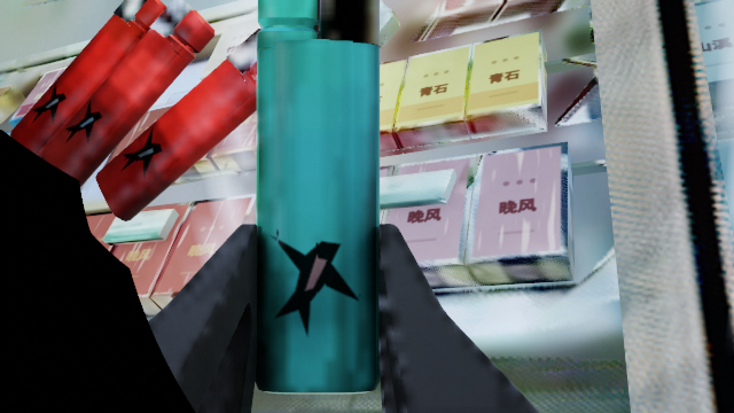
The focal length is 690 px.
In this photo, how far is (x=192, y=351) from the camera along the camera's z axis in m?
0.09

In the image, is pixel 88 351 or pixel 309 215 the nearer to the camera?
pixel 88 351

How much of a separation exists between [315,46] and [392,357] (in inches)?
2.42

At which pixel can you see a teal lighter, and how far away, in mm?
(329,314), 125 mm

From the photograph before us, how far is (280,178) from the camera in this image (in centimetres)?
12.6

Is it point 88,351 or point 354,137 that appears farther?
point 354,137

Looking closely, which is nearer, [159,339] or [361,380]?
[159,339]

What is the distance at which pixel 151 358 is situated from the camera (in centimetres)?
1.7

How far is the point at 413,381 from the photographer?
0.08 meters

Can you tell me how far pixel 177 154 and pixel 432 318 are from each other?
0.16 m

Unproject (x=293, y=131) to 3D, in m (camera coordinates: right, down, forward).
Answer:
(-0.014, -0.014, 0.126)

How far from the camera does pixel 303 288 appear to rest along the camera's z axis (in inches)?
4.91

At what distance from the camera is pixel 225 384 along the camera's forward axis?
0.381 feet

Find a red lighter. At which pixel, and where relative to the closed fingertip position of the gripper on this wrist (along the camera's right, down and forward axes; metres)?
(225, 86), offset (-0.039, -0.049, 0.104)

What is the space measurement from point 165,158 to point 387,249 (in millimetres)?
142

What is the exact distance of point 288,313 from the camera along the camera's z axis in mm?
125

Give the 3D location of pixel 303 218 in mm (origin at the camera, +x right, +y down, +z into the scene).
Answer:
(-12, 2, 125)

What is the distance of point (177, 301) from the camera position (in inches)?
3.85
